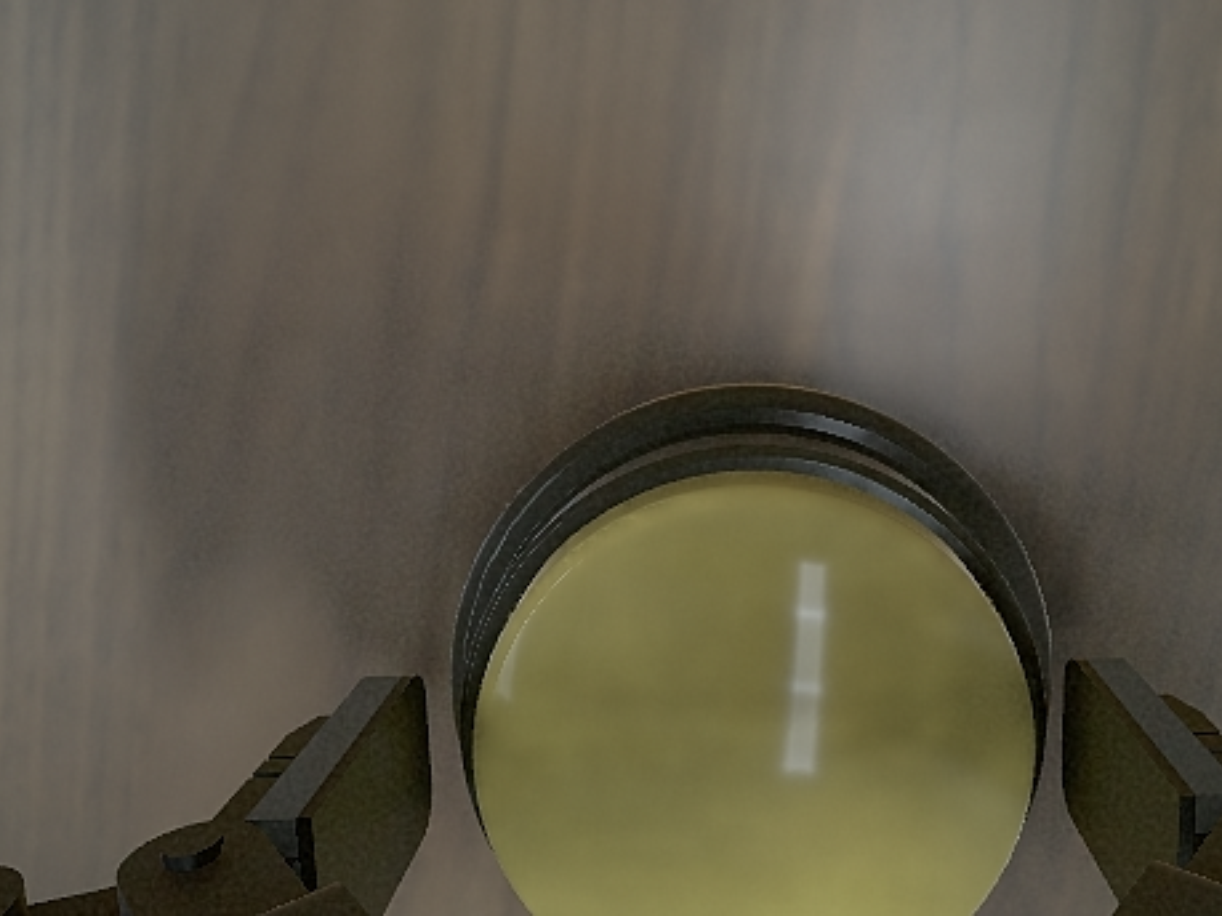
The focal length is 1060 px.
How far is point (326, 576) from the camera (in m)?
0.161
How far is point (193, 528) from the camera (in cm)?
16.0
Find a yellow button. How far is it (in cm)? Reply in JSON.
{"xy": [821, 581], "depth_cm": 12.6}
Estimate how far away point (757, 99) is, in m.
0.152
